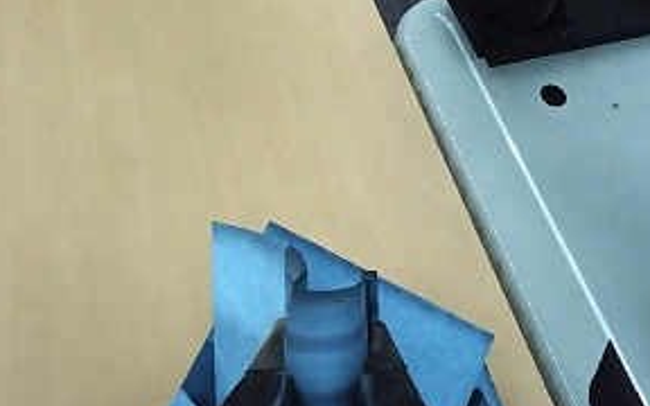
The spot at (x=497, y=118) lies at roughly 0.37m from the camera.
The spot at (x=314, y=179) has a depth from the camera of 0.34m.
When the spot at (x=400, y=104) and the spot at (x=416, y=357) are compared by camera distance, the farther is the spot at (x=400, y=104).
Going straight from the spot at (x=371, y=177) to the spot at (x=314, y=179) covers 0.03m.
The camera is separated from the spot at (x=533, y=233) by 0.34m.
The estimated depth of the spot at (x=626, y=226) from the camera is 0.35m.
